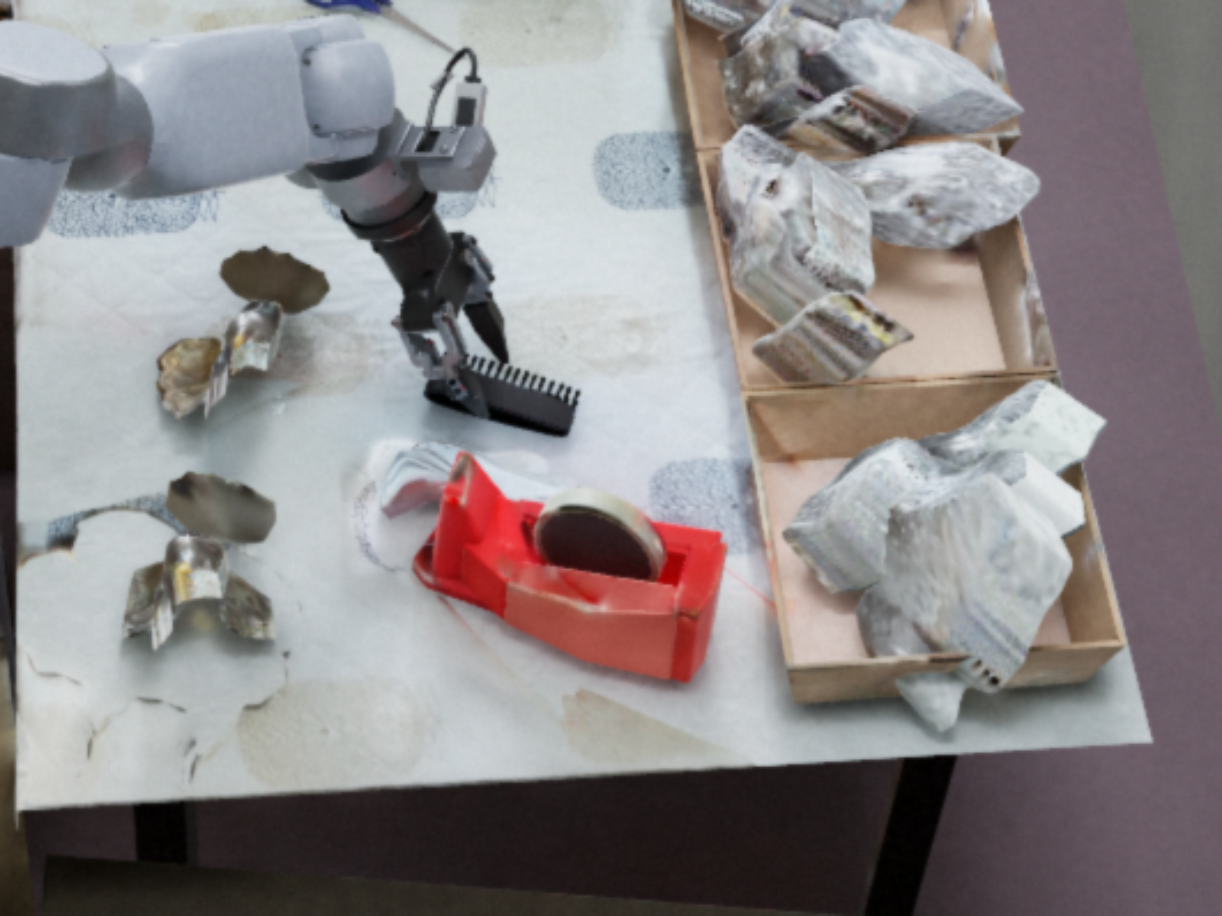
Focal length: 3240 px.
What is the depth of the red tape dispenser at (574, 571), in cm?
224.8
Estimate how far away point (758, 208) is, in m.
2.362
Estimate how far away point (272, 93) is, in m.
2.047
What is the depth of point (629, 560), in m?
2.198
